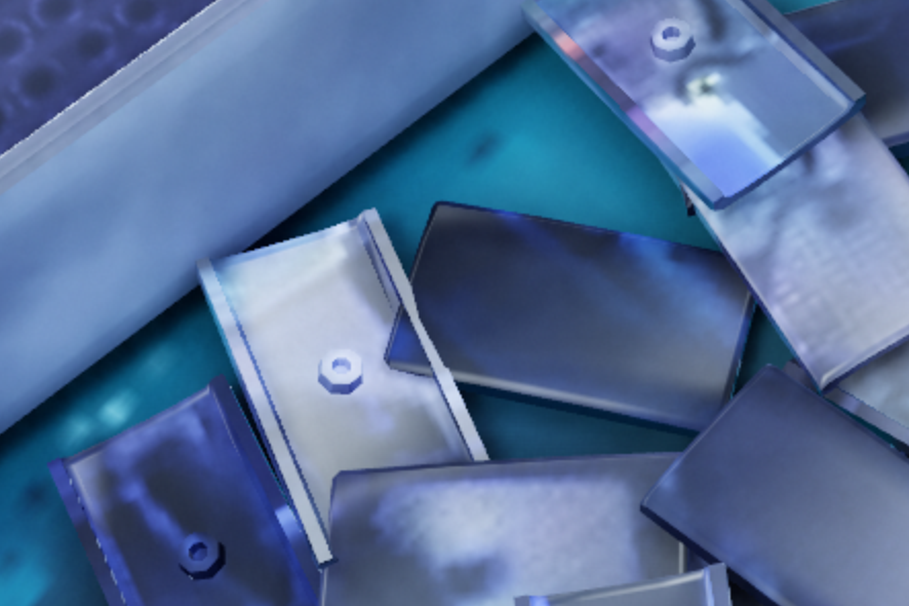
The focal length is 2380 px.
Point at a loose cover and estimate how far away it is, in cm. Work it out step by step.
Position in the image: (538, 313)
Endpoints: (410, 284), (742, 351)
Size in pixels = sqrt((742 - 410)^2 + (351 - 284)^2) = 339 px
True size ≈ 2.7 cm
Depth = focal length * true size / size in pixels = 2380 * 2.7 / 339 = 19.0 cm
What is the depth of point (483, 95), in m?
0.201
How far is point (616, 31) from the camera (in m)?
0.195
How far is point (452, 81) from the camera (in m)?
0.197
